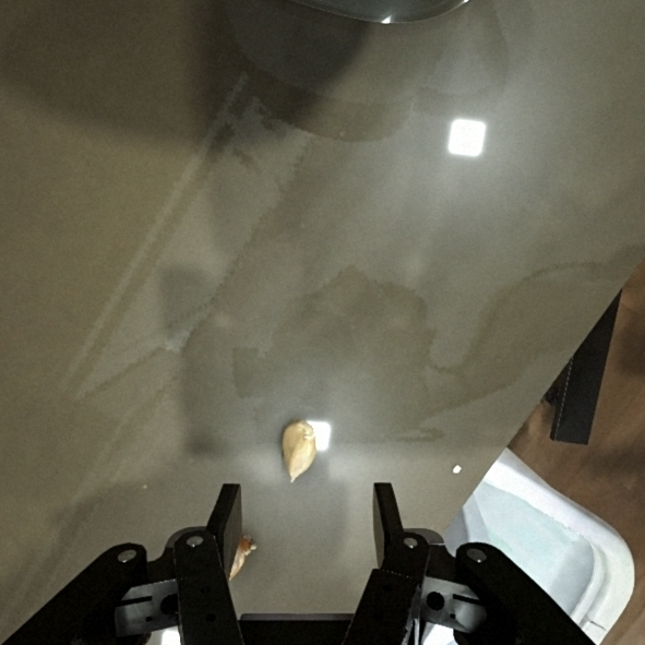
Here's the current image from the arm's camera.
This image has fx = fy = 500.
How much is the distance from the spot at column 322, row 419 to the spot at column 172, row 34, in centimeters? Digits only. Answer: 20.3
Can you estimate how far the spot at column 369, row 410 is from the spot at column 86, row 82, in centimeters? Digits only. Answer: 21.4
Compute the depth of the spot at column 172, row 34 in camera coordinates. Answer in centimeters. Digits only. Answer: 23.3
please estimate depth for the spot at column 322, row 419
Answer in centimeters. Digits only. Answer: 26.3
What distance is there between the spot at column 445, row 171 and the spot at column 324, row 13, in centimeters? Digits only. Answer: 9.4
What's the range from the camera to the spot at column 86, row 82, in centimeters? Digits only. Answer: 23.6
